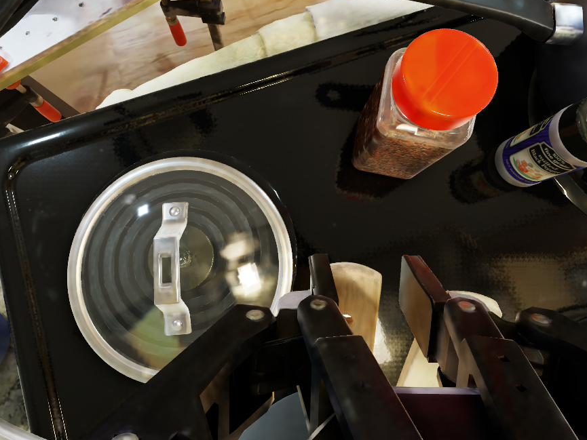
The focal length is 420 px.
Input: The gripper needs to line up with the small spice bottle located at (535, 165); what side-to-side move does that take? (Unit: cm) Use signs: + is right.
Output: 16.4
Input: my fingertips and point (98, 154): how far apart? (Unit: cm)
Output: 28.7
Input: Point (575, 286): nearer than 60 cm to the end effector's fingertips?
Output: Yes.
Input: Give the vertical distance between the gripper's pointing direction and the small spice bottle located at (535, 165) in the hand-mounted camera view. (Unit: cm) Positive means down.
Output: -1.4
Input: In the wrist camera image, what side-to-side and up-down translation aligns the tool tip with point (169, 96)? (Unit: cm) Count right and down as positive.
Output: (-13.4, -6.6)
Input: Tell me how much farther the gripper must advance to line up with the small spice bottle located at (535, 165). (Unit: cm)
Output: 16.1
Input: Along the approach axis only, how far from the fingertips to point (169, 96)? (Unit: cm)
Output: 22.8
